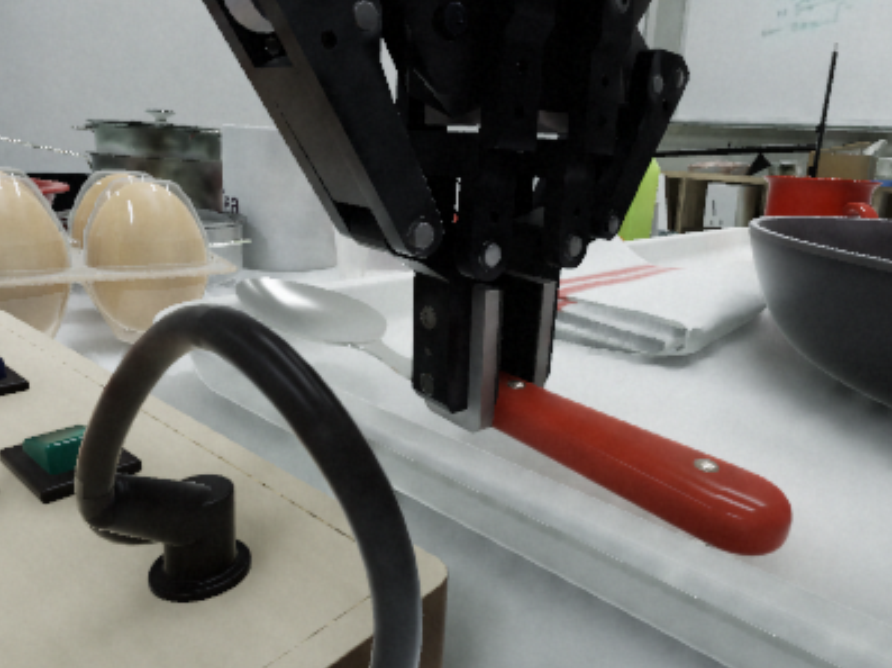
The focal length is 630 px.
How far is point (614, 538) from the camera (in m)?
0.103
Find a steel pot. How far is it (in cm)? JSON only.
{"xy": [205, 145], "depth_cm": 47.1}
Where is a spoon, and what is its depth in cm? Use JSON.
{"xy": [704, 484], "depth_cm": 11.4}
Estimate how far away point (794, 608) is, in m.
0.088
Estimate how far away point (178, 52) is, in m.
1.267
